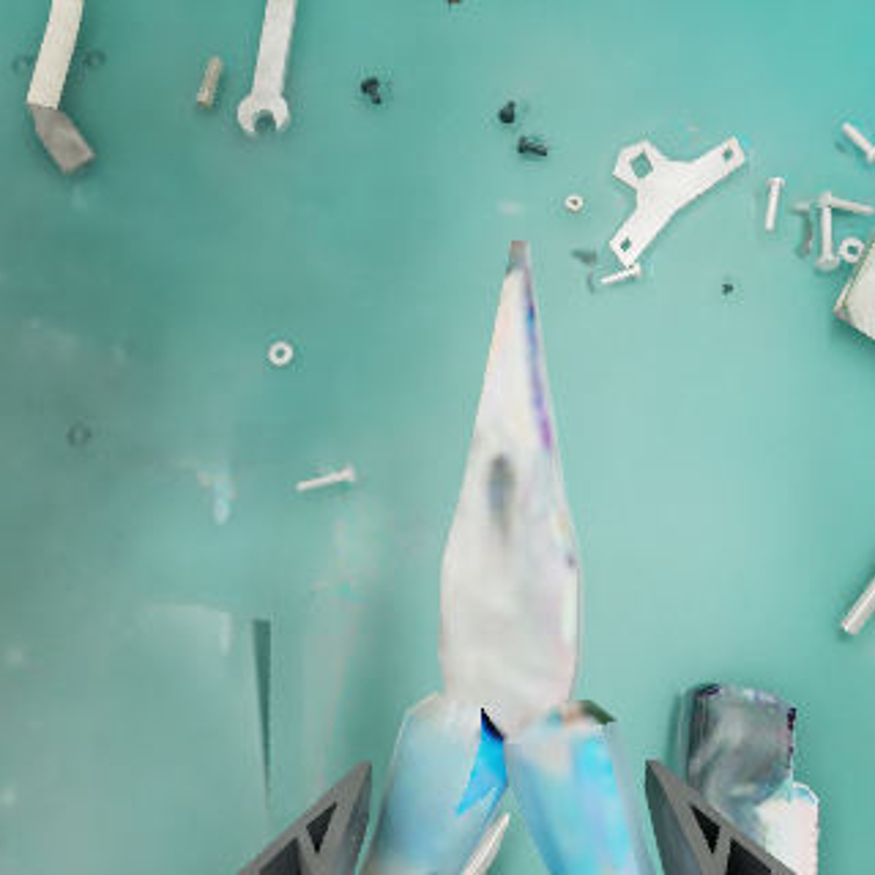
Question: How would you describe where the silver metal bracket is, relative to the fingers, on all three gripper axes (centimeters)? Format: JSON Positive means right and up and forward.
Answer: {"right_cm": 5.6, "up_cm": 5.2, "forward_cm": 20.0}

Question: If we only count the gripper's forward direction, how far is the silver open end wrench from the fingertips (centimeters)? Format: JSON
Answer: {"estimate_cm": 22.3}

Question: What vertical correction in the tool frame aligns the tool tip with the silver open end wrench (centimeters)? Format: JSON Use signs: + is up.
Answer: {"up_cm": 7.9}

